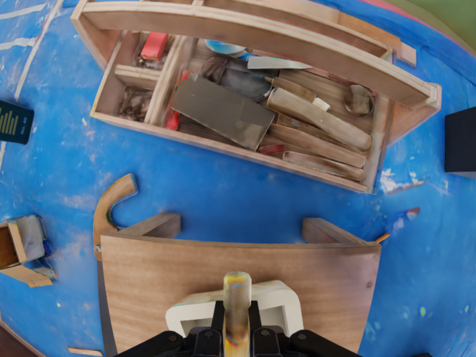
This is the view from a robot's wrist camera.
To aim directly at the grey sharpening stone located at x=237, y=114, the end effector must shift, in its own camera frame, up.
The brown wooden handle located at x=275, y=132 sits 27.4 centimeters from the gripper's fingertips.
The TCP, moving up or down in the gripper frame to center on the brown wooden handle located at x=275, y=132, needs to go 16.2 centimeters up.
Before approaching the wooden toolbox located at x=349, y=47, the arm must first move 12.3 centimeters right and 23.7 centimeters up.
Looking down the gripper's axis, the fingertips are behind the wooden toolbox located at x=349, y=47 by 7.3 centimeters.
